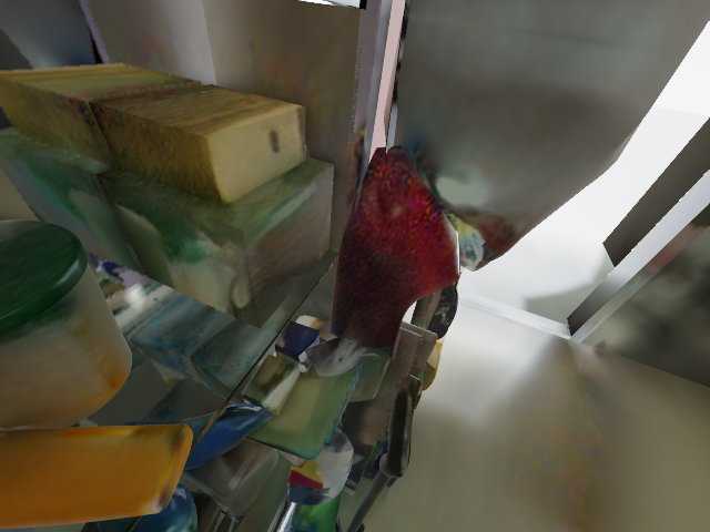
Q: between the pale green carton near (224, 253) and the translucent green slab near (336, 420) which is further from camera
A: the translucent green slab
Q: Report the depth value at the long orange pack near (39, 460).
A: 0.166 m
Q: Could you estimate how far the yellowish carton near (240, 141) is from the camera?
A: 0.217 m
